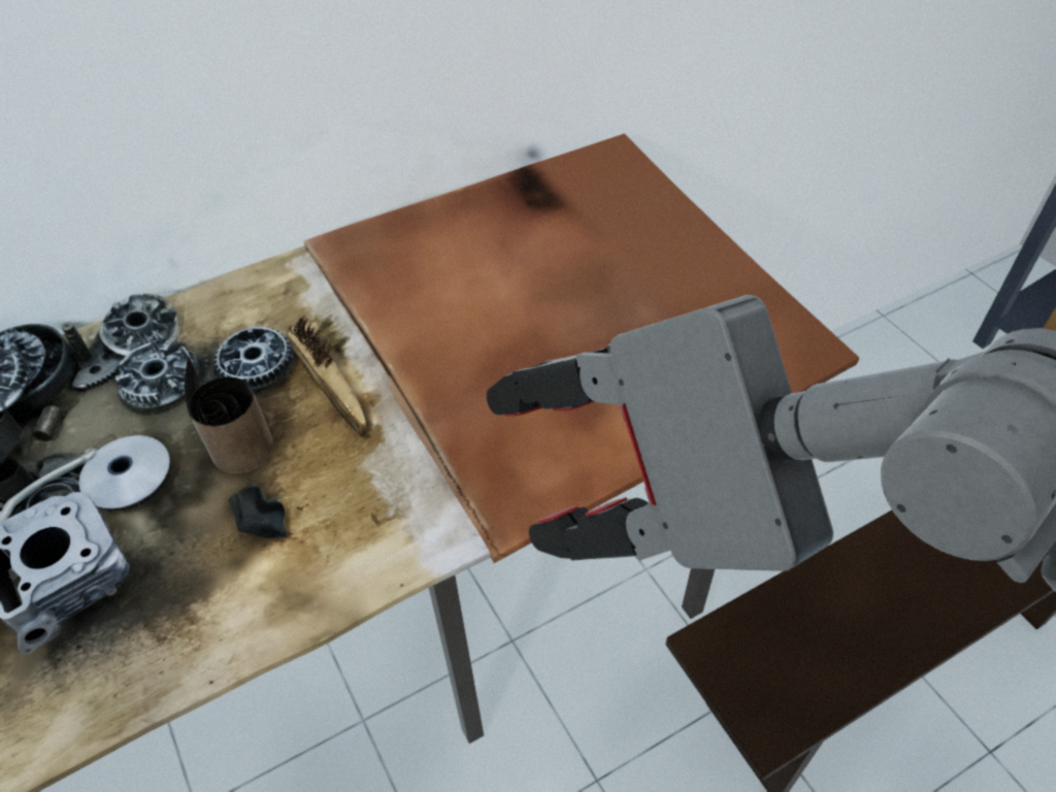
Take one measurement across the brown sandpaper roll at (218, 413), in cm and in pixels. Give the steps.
Physical size ≈ 7.6 cm
Endpoints: (195, 425), (254, 395)
Size in pixels = √((254 - 195)² + (425 - 395)²) = 66 px
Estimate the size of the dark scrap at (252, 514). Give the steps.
Physical size ≈ 5.7 cm
Endpoints: (236, 520), (283, 506)
Size in pixels = √((283 - 236)² + (520 - 506)²) = 49 px
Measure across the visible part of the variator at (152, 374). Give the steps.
Physical size ≈ 10.9 cm
Endpoints: (117, 386), (196, 360)
Size in pixels = √((196 - 117)² + (386 - 360)²) = 83 px
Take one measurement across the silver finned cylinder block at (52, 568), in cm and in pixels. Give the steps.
Physical size ≈ 12.9 cm
Endpoints: (22, 511), (76, 613)
Size in pixels = √((76 - 22)² + (613 - 511)²) = 115 px
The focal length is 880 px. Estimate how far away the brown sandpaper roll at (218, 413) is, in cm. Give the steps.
Depth = focal length · physical size / size in pixels = 880 · 7.6 / 66 = 101.3 cm
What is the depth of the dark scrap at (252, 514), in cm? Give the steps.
Depth = focal length · physical size / size in pixels = 880 · 5.7 / 49 = 102.4 cm
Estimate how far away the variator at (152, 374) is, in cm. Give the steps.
Depth = focal length · physical size / size in pixels = 880 · 10.9 / 83 = 115.6 cm
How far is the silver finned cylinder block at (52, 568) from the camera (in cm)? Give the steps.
Depth = focal length · physical size / size in pixels = 880 · 12.9 / 115 = 98.7 cm
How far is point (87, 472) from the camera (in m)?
1.084
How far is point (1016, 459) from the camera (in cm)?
35.6
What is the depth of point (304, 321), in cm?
121.6
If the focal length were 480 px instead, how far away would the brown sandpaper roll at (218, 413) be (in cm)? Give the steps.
Depth = focal length · physical size / size in pixels = 480 · 7.6 / 66 = 55.3 cm
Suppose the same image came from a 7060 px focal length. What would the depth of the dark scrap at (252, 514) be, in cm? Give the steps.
Depth = focal length · physical size / size in pixels = 7060 · 5.7 / 49 = 821.3 cm
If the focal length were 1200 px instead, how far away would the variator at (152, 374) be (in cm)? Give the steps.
Depth = focal length · physical size / size in pixels = 1200 · 10.9 / 83 = 157.6 cm
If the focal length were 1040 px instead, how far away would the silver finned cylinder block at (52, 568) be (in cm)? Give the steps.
Depth = focal length · physical size / size in pixels = 1040 · 12.9 / 115 = 116.7 cm
